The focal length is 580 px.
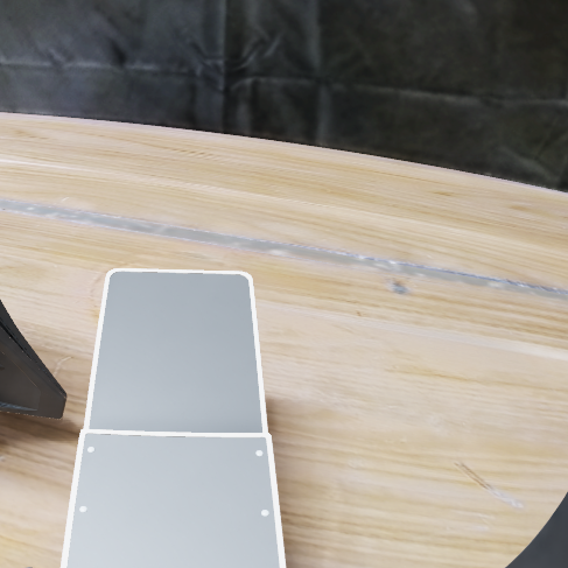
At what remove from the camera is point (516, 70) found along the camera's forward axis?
60.1cm

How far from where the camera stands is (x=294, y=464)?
0.258 metres

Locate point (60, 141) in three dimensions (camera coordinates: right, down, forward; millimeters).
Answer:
(-247, -159, 601)

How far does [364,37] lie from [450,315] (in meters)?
0.361

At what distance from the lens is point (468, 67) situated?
1.987ft

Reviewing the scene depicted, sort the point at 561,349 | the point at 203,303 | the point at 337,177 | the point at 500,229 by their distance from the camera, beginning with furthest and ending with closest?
the point at 337,177
the point at 500,229
the point at 561,349
the point at 203,303

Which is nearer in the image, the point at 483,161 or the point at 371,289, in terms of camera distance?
the point at 371,289

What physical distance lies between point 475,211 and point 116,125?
42.5 centimetres

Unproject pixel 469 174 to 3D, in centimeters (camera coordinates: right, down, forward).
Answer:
(21.5, -12.3, 64.2)

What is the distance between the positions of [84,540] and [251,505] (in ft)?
0.161

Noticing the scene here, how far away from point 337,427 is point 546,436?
0.382 feet

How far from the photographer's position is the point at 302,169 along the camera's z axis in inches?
23.17

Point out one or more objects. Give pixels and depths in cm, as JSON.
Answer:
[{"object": "rectangular case", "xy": [154, 378], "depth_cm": 20.0}]

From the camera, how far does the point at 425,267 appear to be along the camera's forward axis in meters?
0.435

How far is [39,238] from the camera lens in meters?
0.409

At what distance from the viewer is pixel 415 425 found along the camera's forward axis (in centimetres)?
28.9

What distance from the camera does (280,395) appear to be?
29.7 centimetres

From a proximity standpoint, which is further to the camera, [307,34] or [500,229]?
[307,34]
